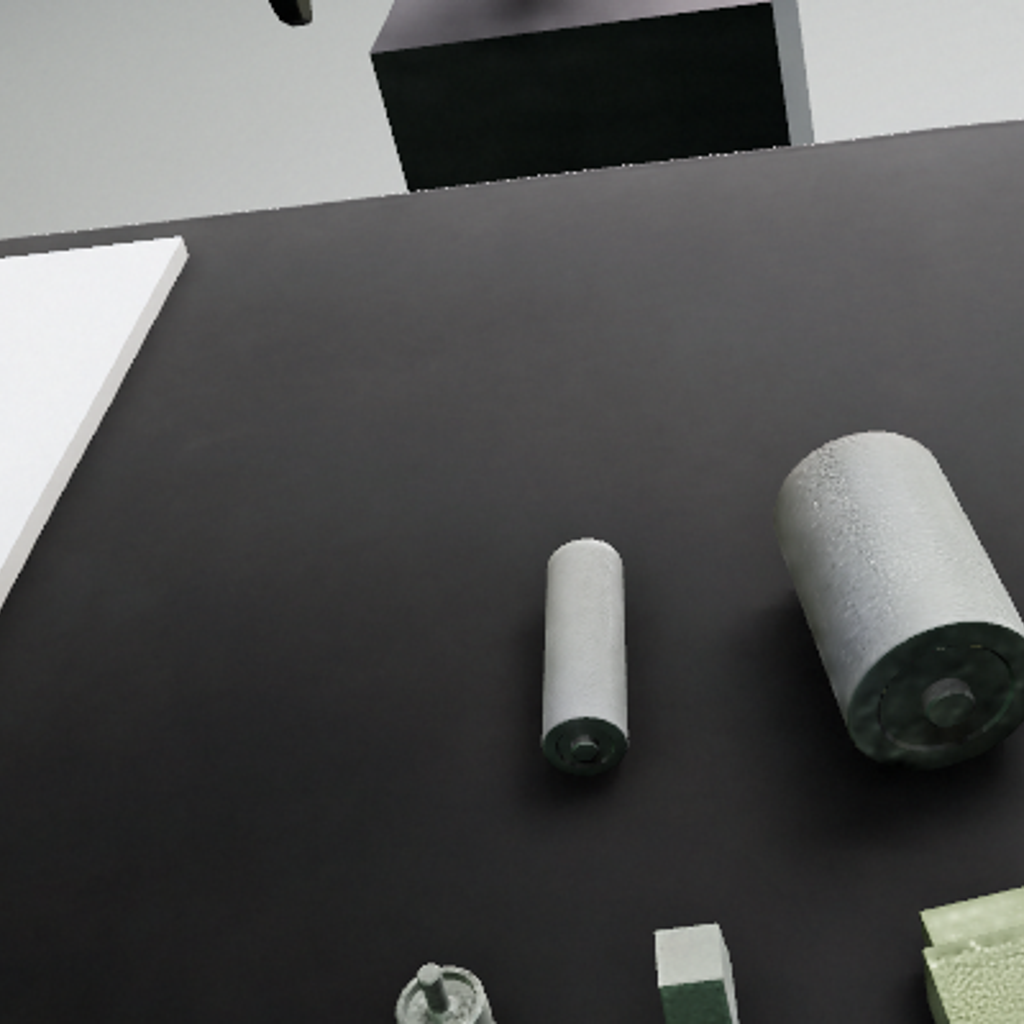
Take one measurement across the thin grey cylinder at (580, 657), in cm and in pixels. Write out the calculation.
Actual size ≈ 1.5 cm
Endpoints: (545, 657), (624, 657)
Size in pixels = 624 - 545 = 79 px
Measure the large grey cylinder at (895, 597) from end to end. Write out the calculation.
Actual size ≈ 6.5 cm
Endpoints: (821, 448), (975, 757)
Size in pixels = √((975 - 821)² + (757 - 448)²) = 345 px
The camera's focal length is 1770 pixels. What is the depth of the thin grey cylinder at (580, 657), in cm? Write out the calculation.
Distance from the camera = focal length × actual size / size in pixels = 1770 × 1.5 / 79 = 33.6 cm
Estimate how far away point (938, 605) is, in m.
0.29
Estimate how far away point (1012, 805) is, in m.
0.30
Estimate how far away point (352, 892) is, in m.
0.31
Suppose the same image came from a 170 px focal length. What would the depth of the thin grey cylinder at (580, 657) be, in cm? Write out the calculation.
Distance from the camera = focal length × actual size / size in pixels = 170 × 1.5 / 79 = 3.2 cm
